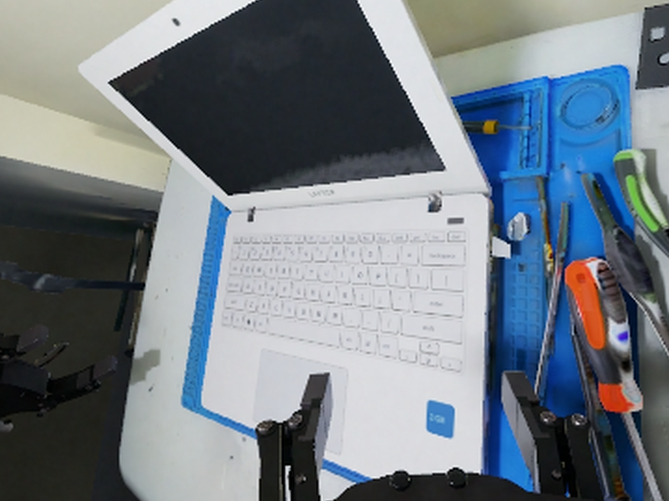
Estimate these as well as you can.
### quick check: the white laptop located at (x=327, y=43) left or right of the tool tip
A. left
B. right
A. left

### hmm, pixel (x=153, y=81)... left of my hand or right?
A. left
B. right
A. left

### How far is pixel (x=394, y=421) from where the fingertips are?
A. 6.2 cm
B. 13.5 cm
B. 13.5 cm

### How far does the hand need to go straight ahead to be even with the white laptop located at (x=327, y=43)?
A. 21.7 cm
B. 46.6 cm
C. 10.1 cm
D. 100.4 cm
C. 10.1 cm

### How far in the gripper's pointing direction does pixel (x=153, y=81) lie beyond the fingertips?
A. 10.9 cm
B. 18.3 cm
C. 31.0 cm
D. 52.4 cm
B. 18.3 cm

### Determine the vertical component, in the gripper camera image, of the white laptop located at (x=327, y=43)'s offset from the gripper's pointing line.
A. up 14.7 cm
B. down 14.7 cm
A. up 14.7 cm

